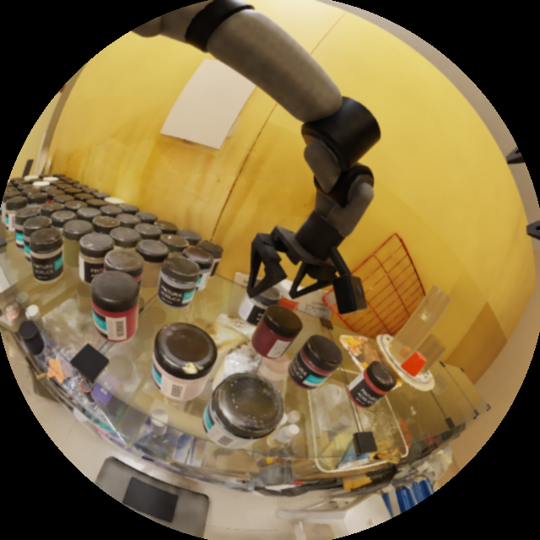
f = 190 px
> Check if the pink jar seen at (174, 384) is closer to camera than pixel (230, 122). Answer yes or no.
yes
> So how far away from us is pixel (86, 208) in this picture?
roughly 28.4 cm
> the depth at pixel (213, 110)?
roughly 35.9 cm
